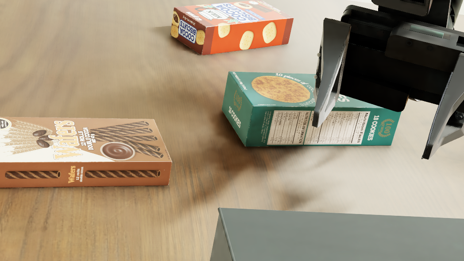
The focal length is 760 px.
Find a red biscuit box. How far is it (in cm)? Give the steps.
Position in the image: (221, 34)
Edges: (170, 32), (293, 22)
Size in pixels = √((293 − 170)² + (32 − 22)²) = 123 px
Actual size ≈ 15.6 cm
Depth = focal length × actual size / size in pixels = 760 × 15.6 / 123 = 96.4 cm
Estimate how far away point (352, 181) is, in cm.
68.5
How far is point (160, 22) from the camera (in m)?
0.960
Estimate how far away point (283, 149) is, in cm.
71.5
